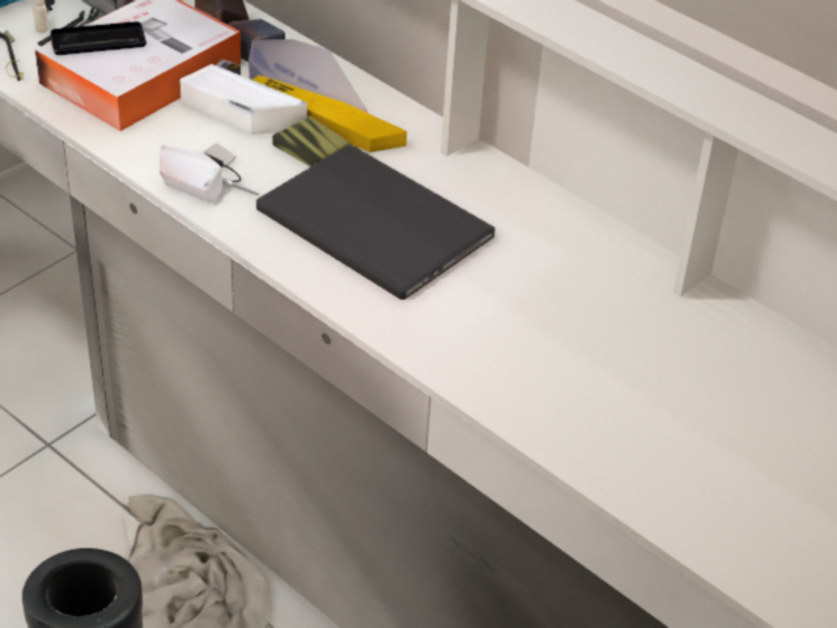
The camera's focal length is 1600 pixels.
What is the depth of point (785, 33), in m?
3.383
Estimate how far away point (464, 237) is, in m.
2.648
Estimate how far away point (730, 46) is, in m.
2.529
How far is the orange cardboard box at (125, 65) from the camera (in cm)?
300.8
